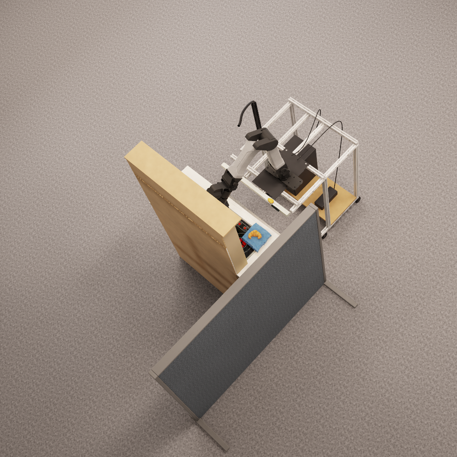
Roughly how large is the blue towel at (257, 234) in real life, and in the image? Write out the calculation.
Real size ~ 10.7 cm
Edge pixels: (249, 245), (263, 228)
Size in the image = sqrt((263 - 249)**2 + (245 - 228)**2) = 22 px
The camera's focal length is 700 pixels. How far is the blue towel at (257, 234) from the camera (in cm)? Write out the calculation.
Depth = focal length * real size / size in the image = 700 * 10.7 / 22 = 340.5 cm
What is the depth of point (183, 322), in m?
3.923
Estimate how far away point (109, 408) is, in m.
3.772
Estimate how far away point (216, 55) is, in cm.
476.3
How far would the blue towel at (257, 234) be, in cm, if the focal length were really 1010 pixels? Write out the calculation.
Depth = focal length * real size / size in the image = 1010 * 10.7 / 22 = 491.2 cm
